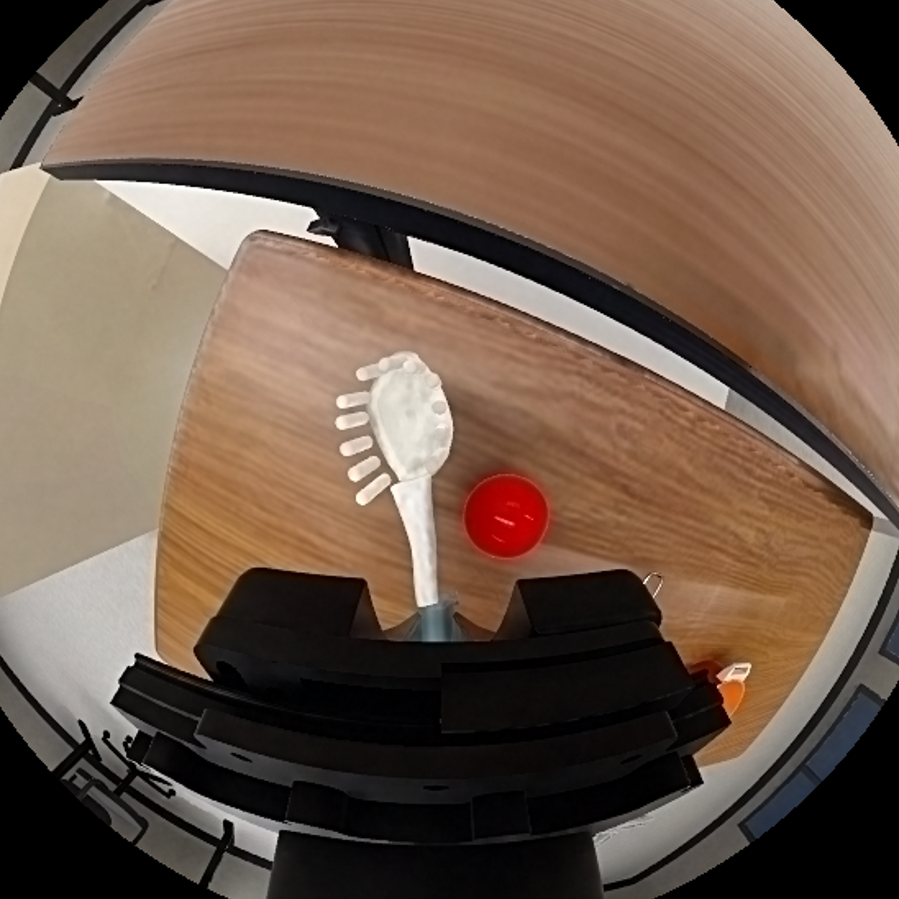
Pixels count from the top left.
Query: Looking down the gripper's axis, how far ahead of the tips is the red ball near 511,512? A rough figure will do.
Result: 0.04 m
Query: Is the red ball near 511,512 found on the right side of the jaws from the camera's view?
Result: yes
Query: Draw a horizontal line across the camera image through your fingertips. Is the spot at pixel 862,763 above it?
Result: no
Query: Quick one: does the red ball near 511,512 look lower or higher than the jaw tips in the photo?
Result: higher
